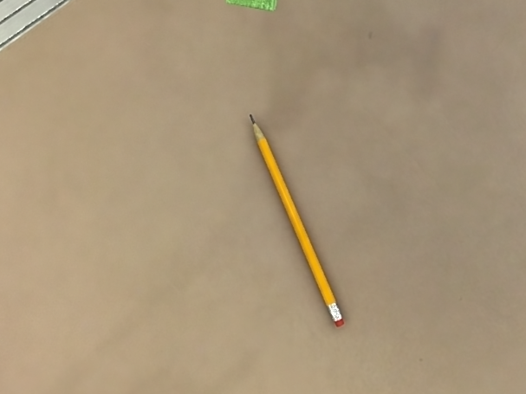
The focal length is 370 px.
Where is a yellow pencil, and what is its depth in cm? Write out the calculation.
Location: (308, 255)
Opposite edges: (250, 114), (341, 326)
Apparent span = sqrt((341 - 250)**2 + (326 - 114)**2) = 231 px
Physical span ~ 18.3 cm
Distance = focal length * physical span / apparent span = 370 * 18.3 / 231 = 29.3 cm
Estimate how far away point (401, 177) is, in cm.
31.0
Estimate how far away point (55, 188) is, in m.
0.308
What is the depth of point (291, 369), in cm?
27.3
